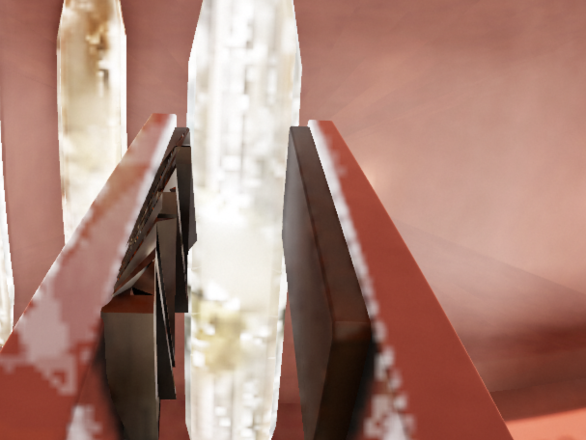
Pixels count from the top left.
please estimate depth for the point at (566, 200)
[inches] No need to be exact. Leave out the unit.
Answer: 6
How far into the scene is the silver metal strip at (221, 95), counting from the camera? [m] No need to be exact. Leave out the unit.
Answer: 0.08
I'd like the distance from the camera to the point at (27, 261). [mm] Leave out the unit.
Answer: 141
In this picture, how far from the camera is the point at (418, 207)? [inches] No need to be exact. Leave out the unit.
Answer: 6
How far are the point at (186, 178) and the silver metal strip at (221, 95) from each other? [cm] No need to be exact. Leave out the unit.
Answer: 2
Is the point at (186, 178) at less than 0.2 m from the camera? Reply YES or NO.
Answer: YES
